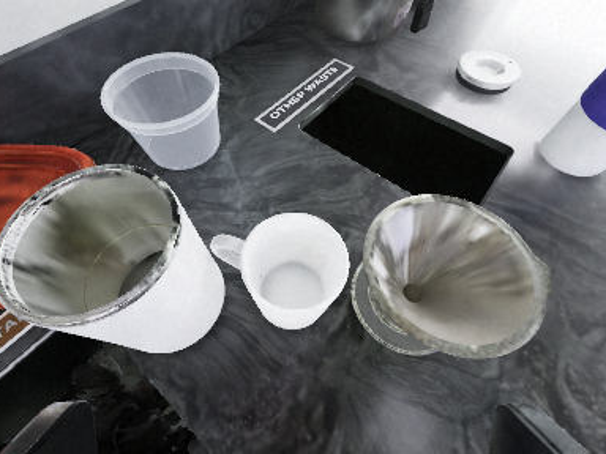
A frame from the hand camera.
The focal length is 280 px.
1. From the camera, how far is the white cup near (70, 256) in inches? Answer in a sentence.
The camera is separated from the white cup near (70, 256) by 6.9 inches.
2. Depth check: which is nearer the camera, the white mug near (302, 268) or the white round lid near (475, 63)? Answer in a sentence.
Between the white mug near (302, 268) and the white round lid near (475, 63), the lens is nearest to the white mug.
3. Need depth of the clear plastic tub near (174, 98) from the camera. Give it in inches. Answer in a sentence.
The clear plastic tub near (174, 98) lies at roughly 13.3 inches from the camera.
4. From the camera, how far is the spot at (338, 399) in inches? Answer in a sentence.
The depth of the spot at (338, 399) is 8.7 inches.
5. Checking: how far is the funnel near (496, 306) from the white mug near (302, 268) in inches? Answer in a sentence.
Between the funnel near (496, 306) and the white mug near (302, 268), the distance is 5.8 inches.
